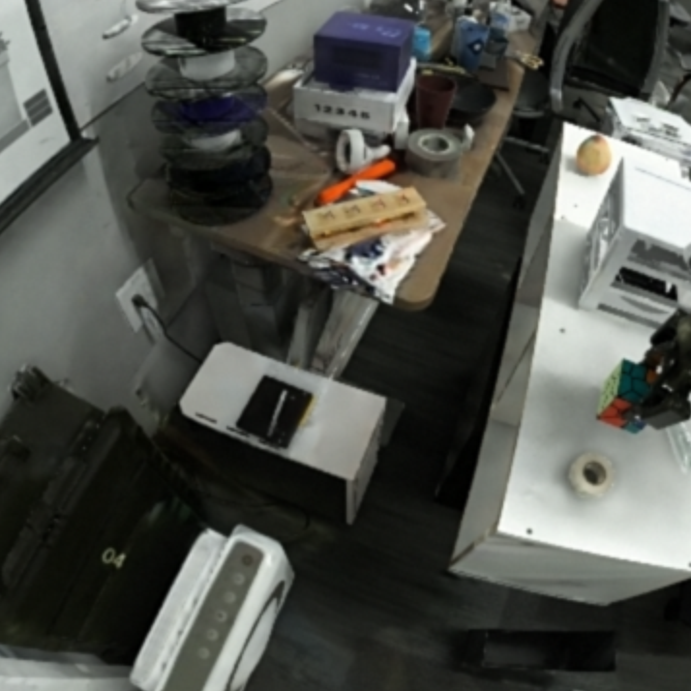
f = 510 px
<question>Checking: how far is the spot at pixel (x=295, y=653) from my camera right now? (Unit: cm) Leave out the unit.</question>
<answer>113.1</answer>
<question>Which would the camera see as farther away: the filament spool at (x=179, y=84) or the puzzle cube at (x=622, y=384)?</question>
<answer>filament spool</answer>
<question>The air purifier at (x=237, y=612) — depth? (Unit: cm) Leave out the unit.</question>
<answer>77.4</answer>
<question>Is the spot at pixel (x=239, y=316) or is the spot at pixel (x=0, y=30) the farther one from the camera?</question>
<answer>spot at pixel (x=239, y=316)</answer>
